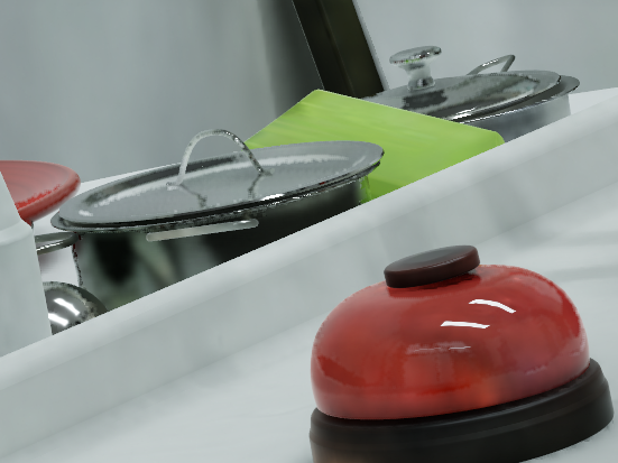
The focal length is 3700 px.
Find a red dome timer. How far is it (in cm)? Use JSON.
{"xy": [431, 381], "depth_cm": 83.9}
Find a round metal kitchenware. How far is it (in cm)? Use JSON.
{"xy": [470, 90], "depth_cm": 125.7}
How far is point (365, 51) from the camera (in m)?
2.35
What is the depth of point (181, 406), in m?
0.97
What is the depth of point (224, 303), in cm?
100.1
